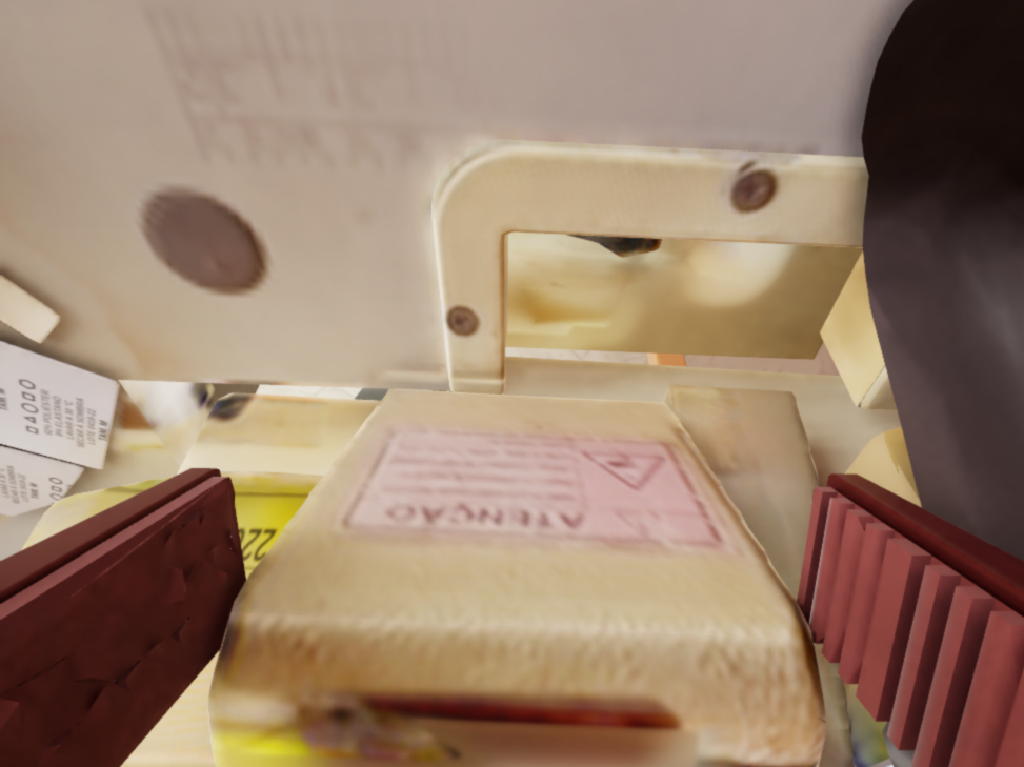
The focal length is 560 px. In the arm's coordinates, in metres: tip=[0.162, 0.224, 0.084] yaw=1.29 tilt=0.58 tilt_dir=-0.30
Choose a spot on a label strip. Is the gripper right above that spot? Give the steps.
Label strip: at (45, 411)
Going straight down, the gripper lands at: (537, 151)
Offset right in the picture: about -0.147 m
Offset up in the picture: about -0.058 m
Picture right, in the arm's axes = (cos(yaw), sin(yaw)) = (cos(1.29), sin(1.29)) = (0.277, 0.961)
Picture up, in the arm's axes = (-sin(yaw), cos(yaw)) = (-0.961, 0.277)
Move = offset right * picture right + offset up * picture up = -0.147 * (0.277, 0.961) + (-0.058) * (-0.961, 0.277) = (0.015, -0.157) m
New position = tip + move = (0.162, 0.224) + (0.015, -0.157) = (0.177, 0.067) m
Distance to move = sqrt(0.015^2 + (-0.157)^2) = 0.158 m
Lined up (within 0.02 m)? 0.158 >= 0.02, so no
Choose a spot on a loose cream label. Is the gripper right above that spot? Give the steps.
Loose cream label: at (22, 320)
Going straight down, the gripper lands at: (537, 151)
Offset right in the picture: about -0.132 m
Offset up in the picture: about -0.025 m
Picture right, in the arm's axes = (cos(yaw), sin(yaw)) = (cos(1.29), sin(1.29)) = (0.277, 0.961)
Picture up, in the arm's axes = (-sin(yaw), cos(yaw)) = (-0.961, 0.277)
Move = offset right * picture right + offset up * picture up = -0.132 * (0.277, 0.961) + (-0.025) * (-0.961, 0.277) = (-0.013, -0.134) m
New position = tip + move = (0.162, 0.224) + (-0.013, -0.134) = (0.149, 0.090) m
Distance to move = sqrt((-0.013)^2 + (-0.134)^2) = 0.135 m
Lined up (within 0.02 m)? 0.135 >= 0.02, so no
